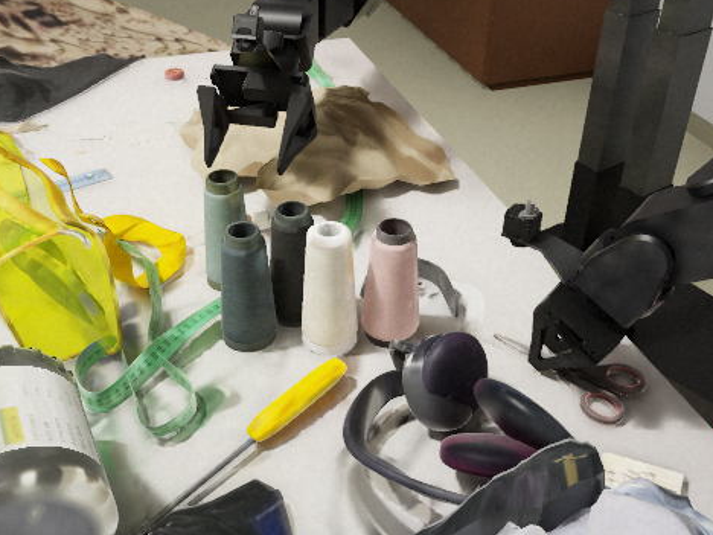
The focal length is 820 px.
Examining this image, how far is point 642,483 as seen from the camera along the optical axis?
53.0cm

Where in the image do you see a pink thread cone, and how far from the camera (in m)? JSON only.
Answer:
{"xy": [396, 235], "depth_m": 0.739}

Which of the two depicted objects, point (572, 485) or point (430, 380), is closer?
point (572, 485)

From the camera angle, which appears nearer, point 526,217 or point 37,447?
point 37,447

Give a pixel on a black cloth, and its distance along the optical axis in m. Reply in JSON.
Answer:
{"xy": [6, 83], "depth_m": 1.155}

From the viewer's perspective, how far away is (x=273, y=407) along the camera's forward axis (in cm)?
67.3

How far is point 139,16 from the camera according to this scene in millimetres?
2576

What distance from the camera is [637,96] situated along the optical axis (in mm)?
1318

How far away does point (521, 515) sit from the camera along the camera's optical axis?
50.1 cm

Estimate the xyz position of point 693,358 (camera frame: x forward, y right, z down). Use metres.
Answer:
(1.511, 0.623, 0.169)

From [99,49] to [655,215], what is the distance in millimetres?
2067

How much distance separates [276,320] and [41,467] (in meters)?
0.297

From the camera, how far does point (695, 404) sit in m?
1.101

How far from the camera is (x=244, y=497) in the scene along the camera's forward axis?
0.613 m

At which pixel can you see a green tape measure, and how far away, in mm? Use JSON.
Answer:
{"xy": [139, 366], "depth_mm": 720}

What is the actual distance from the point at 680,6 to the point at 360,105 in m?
0.484

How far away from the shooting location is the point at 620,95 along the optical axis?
1.289 meters

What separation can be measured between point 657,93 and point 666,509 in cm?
87.3

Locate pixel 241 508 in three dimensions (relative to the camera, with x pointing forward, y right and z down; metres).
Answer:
(0.602, -0.082, 0.172)

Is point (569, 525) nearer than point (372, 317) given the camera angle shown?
Yes

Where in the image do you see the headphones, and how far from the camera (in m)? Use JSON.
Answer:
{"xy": [434, 394], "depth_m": 0.657}
